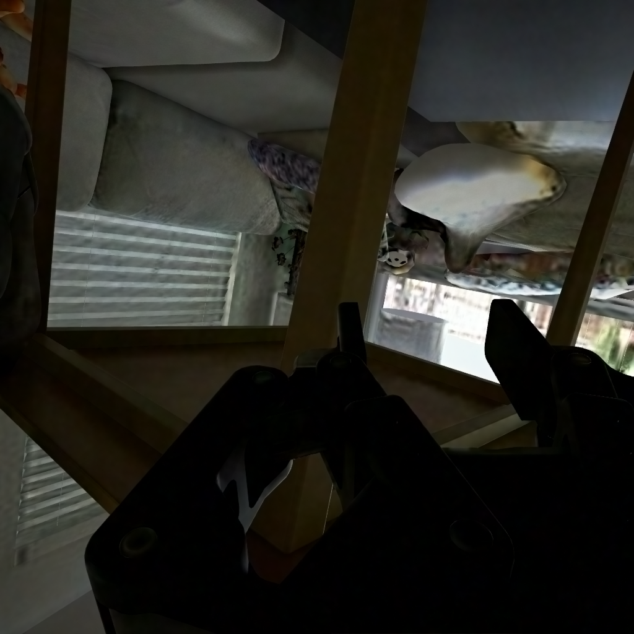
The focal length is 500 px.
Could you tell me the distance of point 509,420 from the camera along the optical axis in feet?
1.79

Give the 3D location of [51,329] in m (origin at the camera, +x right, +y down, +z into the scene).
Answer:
(-0.288, 0.014, 0.544)

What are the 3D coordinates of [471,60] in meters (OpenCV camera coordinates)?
(0.262, -0.435, 0.851)

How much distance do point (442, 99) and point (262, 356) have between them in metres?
0.73

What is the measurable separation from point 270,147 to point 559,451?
64.84 inches

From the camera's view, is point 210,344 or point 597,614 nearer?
point 597,614

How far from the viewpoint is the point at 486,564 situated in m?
0.07

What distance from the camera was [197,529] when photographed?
0.08 metres

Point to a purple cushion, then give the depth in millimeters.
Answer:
(299, 168), 1536 millimeters

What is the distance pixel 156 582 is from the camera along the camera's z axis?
0.07 meters

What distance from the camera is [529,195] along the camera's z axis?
4.824 ft

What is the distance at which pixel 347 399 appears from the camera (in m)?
0.11

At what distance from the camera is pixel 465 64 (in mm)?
871

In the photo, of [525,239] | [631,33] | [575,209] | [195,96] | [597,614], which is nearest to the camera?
[597,614]

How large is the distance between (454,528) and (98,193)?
1.56 m

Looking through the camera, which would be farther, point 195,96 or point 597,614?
point 195,96

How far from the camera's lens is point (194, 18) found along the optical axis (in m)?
0.88

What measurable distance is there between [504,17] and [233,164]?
1.21m

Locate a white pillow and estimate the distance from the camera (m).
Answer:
[488,175], 1.400 m
